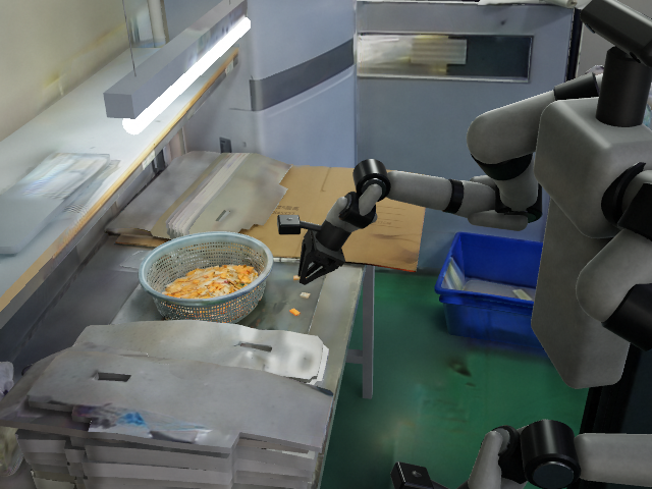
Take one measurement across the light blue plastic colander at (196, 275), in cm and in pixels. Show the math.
Physical size ≈ 25.9 cm
Endpoints: (137, 273), (265, 279)
Size in the image = √((265 - 137)² + (279 - 273)²) = 128 px
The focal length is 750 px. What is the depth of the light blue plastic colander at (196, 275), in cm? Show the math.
Depth = focal length × physical size / size in the image = 750 × 25.9 / 128 = 151.8 cm
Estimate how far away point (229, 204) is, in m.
1.852
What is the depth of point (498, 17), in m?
2.456
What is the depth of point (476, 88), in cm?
259.6
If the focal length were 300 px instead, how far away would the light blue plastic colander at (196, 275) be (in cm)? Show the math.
Depth = focal length × physical size / size in the image = 300 × 25.9 / 128 = 60.7 cm
